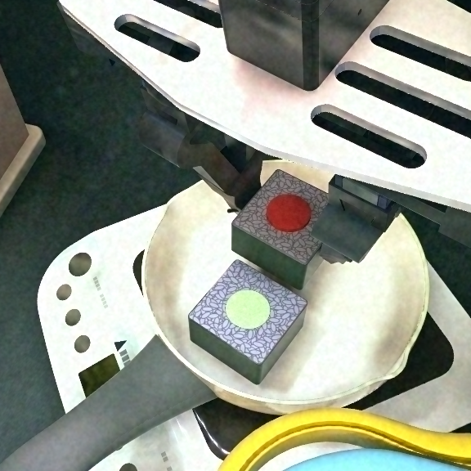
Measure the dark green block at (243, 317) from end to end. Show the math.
Physical size ≈ 4.1 cm
Endpoints: (207, 292), (287, 347)
Apparent size = √((287 - 207)² + (347 - 292)²) = 97 px
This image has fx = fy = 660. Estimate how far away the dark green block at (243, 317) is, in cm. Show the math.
Distance = focal length · physical size / apparent size = 660 · 4.1 / 97 = 27.9 cm
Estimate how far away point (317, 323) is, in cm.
29.2
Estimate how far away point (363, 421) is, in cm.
18.0
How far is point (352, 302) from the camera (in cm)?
29.5
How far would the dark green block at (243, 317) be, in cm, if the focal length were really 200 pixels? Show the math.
Distance = focal length · physical size / apparent size = 200 · 4.1 / 97 = 8.5 cm
